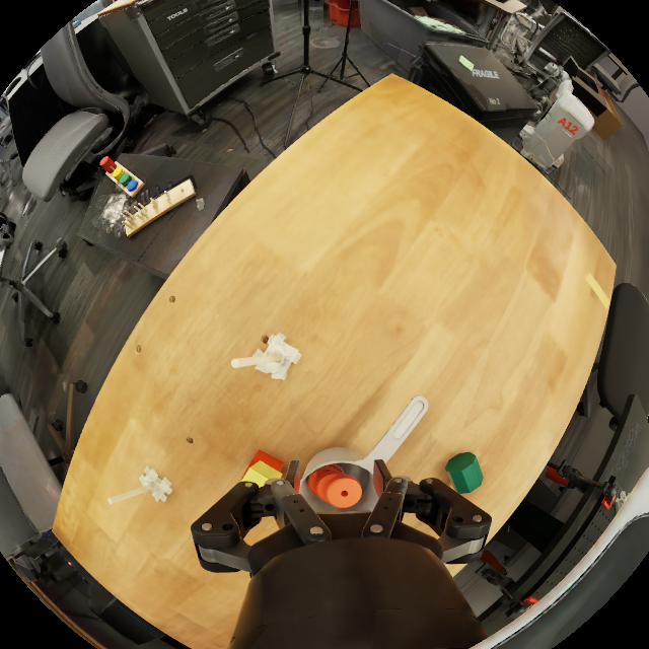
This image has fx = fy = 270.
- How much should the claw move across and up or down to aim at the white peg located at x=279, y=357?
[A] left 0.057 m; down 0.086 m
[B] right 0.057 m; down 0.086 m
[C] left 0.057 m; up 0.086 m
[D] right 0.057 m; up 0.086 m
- [C] left 0.057 m; up 0.086 m
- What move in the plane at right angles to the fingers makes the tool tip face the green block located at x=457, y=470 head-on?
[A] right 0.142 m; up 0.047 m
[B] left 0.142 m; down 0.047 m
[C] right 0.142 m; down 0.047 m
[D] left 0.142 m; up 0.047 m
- [C] right 0.142 m; down 0.047 m
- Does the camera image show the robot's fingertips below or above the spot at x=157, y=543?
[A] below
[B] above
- [B] above
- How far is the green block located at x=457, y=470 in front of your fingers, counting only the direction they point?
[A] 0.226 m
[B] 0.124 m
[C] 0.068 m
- [C] 0.068 m
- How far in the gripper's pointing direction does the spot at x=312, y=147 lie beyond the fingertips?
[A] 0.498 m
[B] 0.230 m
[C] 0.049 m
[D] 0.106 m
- [D] 0.106 m
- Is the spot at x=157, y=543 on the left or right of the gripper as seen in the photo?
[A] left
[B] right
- [A] left
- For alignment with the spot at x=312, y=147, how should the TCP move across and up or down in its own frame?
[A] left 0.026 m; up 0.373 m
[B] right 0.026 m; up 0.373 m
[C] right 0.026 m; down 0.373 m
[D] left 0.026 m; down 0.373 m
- [A] left 0.026 m; up 0.373 m
